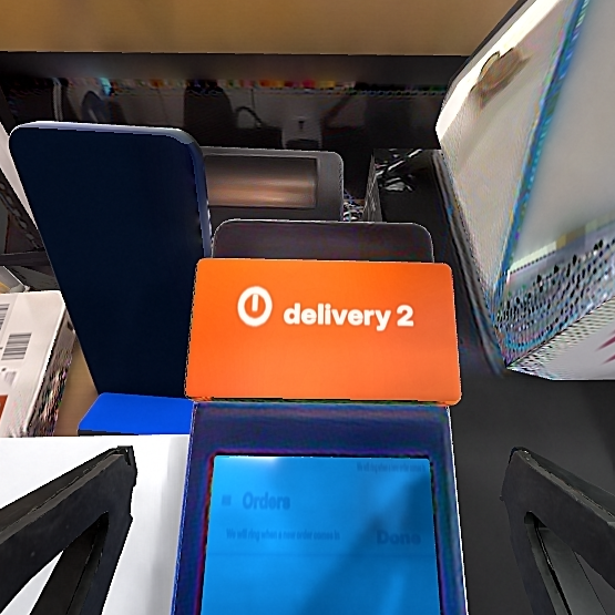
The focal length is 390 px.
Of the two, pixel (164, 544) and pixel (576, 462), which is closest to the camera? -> Checking pixel (164, 544) against pixel (576, 462), the one with less depth is pixel (164, 544).
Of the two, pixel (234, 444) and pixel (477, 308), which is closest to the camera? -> Checking pixel (234, 444) against pixel (477, 308), the one with less depth is pixel (234, 444).
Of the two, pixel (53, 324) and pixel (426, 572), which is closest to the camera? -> Checking pixel (53, 324) against pixel (426, 572), the one with less depth is pixel (426, 572).
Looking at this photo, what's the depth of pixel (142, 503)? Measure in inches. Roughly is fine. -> Relative to the camera, pixel (142, 503) sits at a depth of 5 inches.
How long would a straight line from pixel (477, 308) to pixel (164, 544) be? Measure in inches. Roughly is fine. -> Straight-line distance, pixel (477, 308) to pixel (164, 544): 8 inches.
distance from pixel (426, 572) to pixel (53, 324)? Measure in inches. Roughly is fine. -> Measured point to point, pixel (426, 572) and pixel (53, 324) are 13 inches apart.
